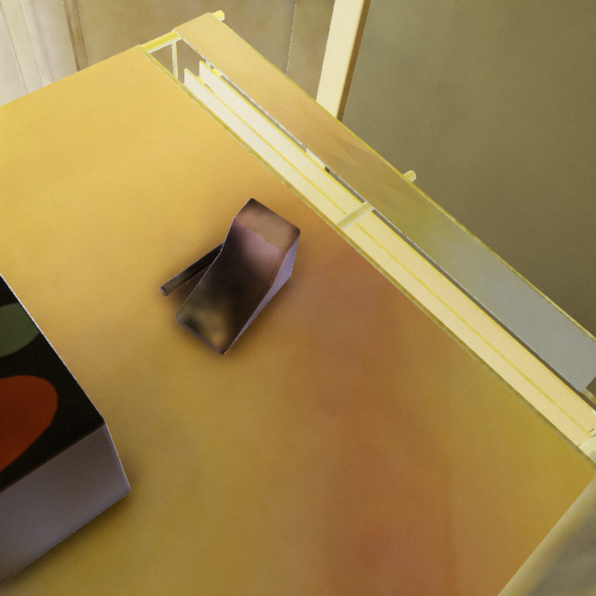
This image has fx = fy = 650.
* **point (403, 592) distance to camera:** 23.6 cm
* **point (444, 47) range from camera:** 30.2 cm
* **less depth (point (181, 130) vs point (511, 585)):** Point (511, 585)
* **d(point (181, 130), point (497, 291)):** 17.8 cm
